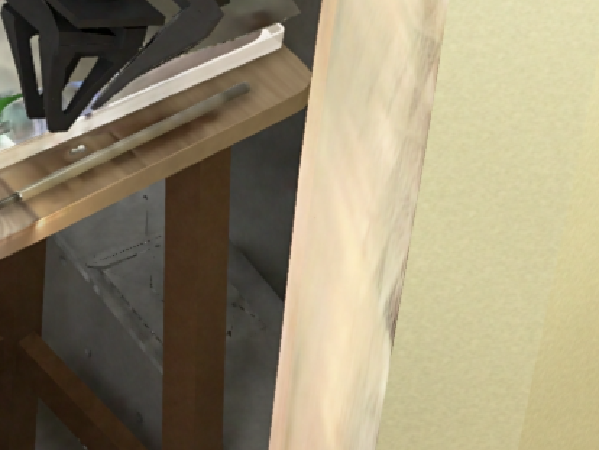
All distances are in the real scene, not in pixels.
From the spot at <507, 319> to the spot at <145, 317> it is 0.69 metres.
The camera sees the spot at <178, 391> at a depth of 2.78 metres.
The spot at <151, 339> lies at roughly 2.97 metres from the camera.
